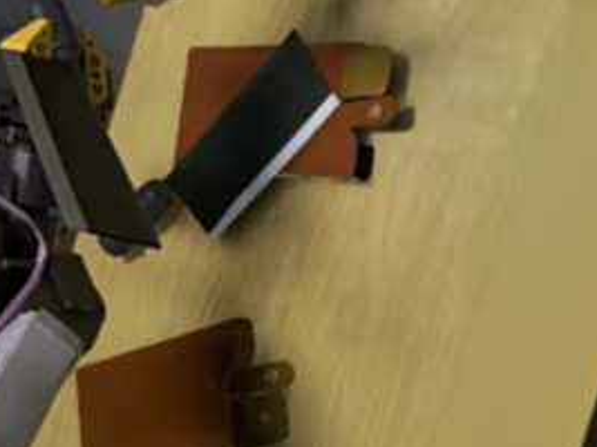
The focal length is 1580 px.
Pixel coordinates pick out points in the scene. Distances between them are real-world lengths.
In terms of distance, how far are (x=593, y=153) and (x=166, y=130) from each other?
47.0 centimetres

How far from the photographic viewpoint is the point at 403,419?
1.300m

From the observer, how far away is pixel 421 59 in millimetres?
1332

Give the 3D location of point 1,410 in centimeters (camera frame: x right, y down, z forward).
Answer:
(-20.3, 12.8, 107.8)

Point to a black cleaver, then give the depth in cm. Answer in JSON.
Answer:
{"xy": [86, 200], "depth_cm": 110.9}

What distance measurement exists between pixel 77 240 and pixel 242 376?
0.271m

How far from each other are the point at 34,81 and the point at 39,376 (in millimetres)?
220

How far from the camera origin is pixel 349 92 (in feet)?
4.422

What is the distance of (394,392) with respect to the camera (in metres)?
1.309

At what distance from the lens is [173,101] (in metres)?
1.522

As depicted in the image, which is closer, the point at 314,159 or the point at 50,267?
the point at 50,267

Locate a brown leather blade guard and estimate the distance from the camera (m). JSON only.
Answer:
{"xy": [119, 412], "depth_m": 1.496}

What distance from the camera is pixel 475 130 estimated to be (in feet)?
4.224

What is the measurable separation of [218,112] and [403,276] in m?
0.261

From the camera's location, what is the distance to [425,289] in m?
1.301

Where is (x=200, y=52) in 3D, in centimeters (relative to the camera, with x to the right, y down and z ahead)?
(-9.3, -16.2, 149.0)

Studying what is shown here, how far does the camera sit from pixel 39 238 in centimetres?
118.9
